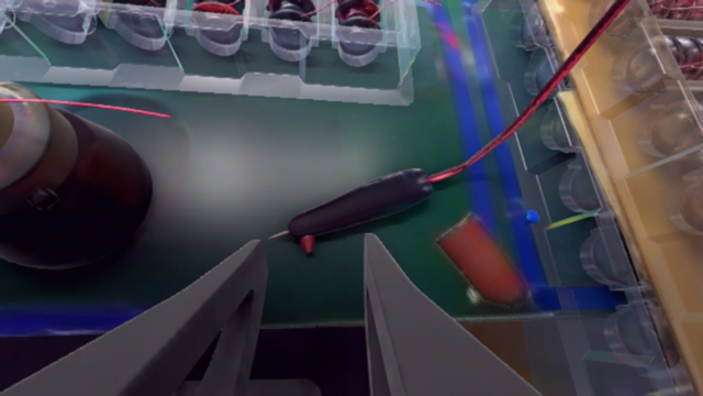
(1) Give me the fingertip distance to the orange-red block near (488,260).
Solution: 19 centimeters
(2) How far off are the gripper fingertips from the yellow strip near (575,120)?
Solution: 25 centimeters
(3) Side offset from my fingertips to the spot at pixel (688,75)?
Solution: 25 centimeters right
